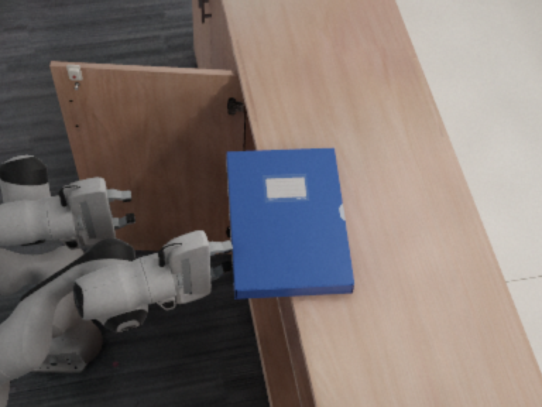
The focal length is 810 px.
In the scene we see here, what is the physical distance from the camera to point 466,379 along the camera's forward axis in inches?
57.39

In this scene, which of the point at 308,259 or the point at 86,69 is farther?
the point at 86,69

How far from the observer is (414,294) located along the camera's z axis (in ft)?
5.07

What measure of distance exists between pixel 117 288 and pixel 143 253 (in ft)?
3.69

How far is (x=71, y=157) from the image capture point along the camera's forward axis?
2.76 metres

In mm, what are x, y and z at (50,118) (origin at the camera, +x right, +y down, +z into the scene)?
(-773, -299, 2851)

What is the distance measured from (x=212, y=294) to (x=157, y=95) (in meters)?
0.80

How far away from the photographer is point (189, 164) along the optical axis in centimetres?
215.0

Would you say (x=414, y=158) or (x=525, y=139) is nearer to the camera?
(x=414, y=158)

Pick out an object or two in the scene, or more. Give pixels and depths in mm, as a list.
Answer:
- blue folder (308, 253): 1536 mm

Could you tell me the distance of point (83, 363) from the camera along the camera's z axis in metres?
2.35

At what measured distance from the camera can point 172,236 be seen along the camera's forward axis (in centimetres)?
246.6

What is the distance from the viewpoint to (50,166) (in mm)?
2740

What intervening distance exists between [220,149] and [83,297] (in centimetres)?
73.7

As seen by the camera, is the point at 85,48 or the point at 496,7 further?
the point at 85,48

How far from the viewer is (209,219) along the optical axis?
2380 millimetres

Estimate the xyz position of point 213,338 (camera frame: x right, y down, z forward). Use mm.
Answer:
(-171, 403, 2431)

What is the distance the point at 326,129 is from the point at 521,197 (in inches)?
19.05
